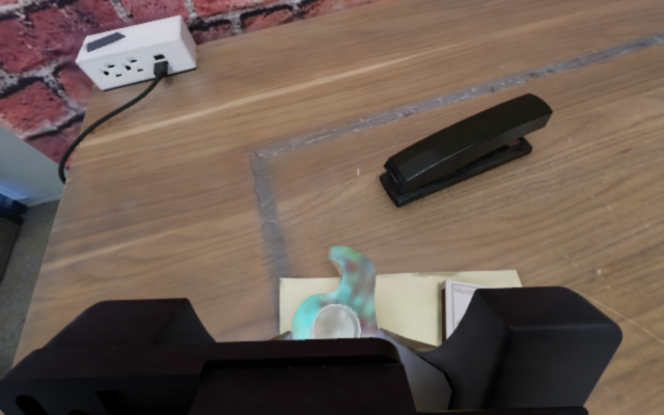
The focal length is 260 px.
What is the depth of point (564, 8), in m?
0.40
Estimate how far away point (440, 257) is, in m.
0.22
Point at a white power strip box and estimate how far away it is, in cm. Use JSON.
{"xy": [126, 58], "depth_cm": 35.0}
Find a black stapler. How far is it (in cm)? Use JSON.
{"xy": [528, 113], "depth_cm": 22.1}
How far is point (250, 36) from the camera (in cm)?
42.3
